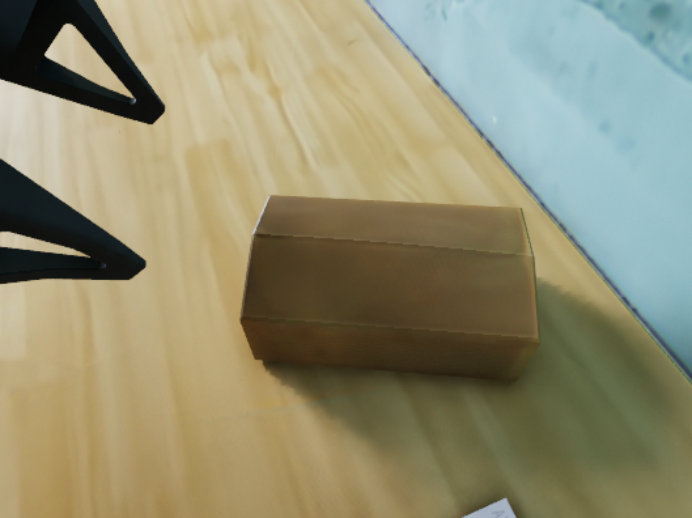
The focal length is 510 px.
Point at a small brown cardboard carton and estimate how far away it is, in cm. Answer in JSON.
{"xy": [336, 250], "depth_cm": 26.6}
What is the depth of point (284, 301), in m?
0.259
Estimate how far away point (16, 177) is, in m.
0.165
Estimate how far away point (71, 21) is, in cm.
23.4
